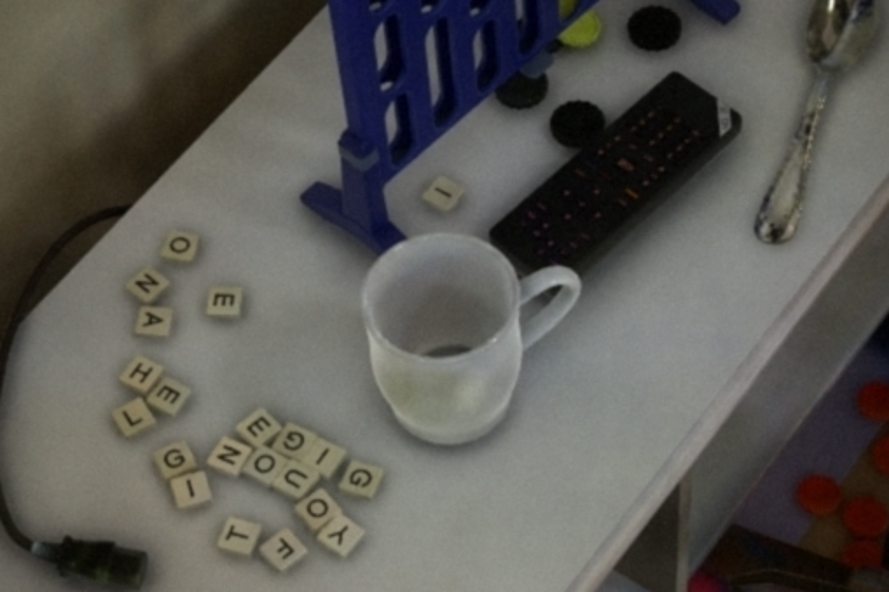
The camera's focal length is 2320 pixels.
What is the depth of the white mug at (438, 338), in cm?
124.5
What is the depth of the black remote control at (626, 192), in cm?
136.8
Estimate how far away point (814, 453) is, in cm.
174.3
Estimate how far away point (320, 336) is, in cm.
130.1
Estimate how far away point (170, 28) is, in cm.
141.9
